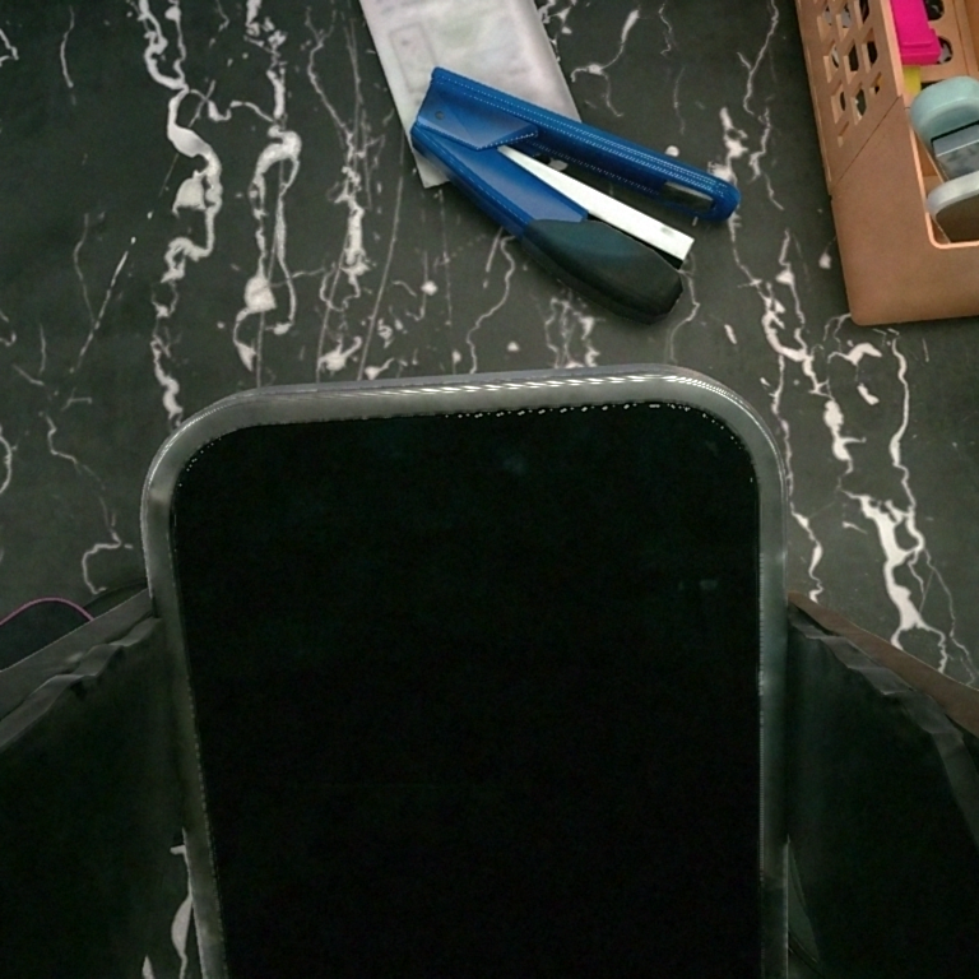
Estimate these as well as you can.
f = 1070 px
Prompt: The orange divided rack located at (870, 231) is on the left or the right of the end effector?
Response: Right

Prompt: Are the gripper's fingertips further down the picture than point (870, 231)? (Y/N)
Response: Y

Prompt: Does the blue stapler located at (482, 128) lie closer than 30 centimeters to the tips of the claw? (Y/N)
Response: N

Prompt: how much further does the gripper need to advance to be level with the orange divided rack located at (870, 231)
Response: 12.2 inches

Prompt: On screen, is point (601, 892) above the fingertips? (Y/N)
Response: N

